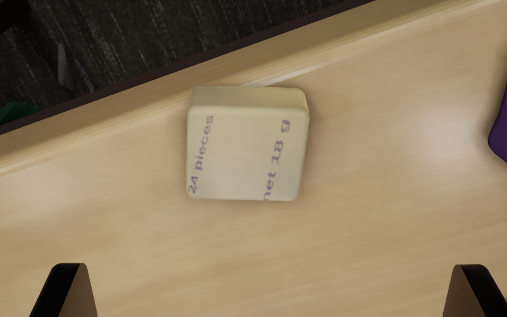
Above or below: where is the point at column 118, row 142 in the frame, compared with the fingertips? above
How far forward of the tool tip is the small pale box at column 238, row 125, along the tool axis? 0.061 metres
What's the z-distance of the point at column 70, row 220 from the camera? 0.238 metres
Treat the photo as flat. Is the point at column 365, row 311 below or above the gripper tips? below
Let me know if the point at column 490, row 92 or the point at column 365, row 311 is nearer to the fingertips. the point at column 490, row 92
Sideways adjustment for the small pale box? 0.009 metres left
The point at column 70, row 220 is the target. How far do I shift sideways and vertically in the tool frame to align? 0.084 metres left and 0.048 metres down
